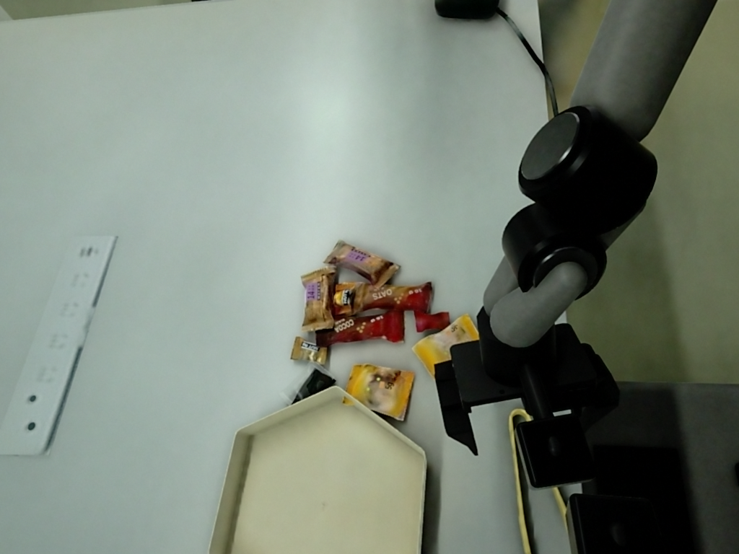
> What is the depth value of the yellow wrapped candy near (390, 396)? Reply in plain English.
The yellow wrapped candy near (390, 396) sits about 56.2 centimeters away.
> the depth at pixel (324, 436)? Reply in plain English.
57.7 centimeters or so.
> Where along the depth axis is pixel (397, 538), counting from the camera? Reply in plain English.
Maybe 52.1 centimeters.
